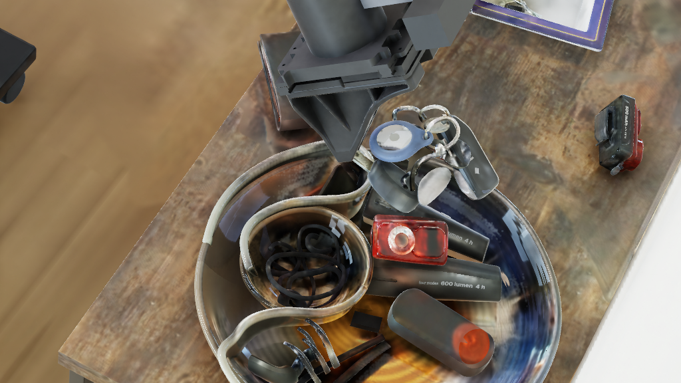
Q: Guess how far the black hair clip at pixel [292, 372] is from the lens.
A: about 1.2 m
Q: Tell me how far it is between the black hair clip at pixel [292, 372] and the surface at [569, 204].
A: about 0.3 m
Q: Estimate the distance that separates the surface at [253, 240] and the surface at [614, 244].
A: about 0.3 m
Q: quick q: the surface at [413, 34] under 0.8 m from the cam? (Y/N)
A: N
